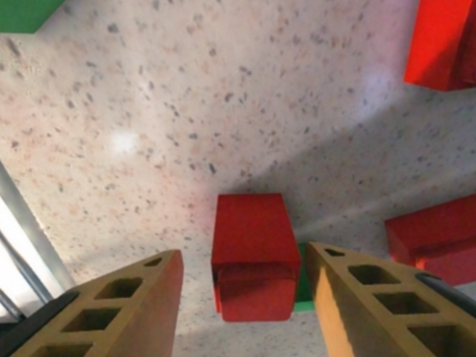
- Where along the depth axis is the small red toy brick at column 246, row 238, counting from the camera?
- Depth: 8.5 cm.
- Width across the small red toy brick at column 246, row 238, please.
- I'd say 3.2 cm.
